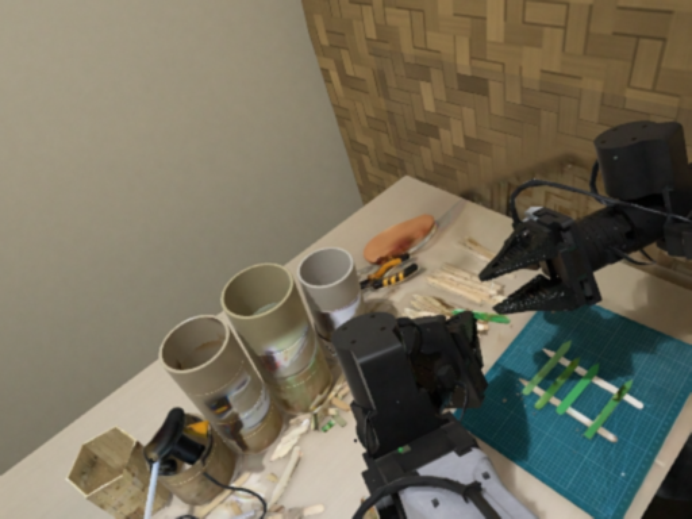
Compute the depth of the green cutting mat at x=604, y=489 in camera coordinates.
approximately 56.7 centimeters

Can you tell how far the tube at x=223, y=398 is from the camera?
approximately 58.7 centimeters

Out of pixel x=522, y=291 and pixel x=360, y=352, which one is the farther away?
pixel x=522, y=291

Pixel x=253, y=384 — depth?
approximately 62.3 centimeters

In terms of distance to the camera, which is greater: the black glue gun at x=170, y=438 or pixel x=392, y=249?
pixel x=392, y=249

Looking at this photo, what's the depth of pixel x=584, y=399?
approximately 65.1 centimeters

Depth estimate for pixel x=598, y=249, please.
approximately 49.4 centimeters

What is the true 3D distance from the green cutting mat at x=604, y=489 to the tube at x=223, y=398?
approximately 46.3 centimeters

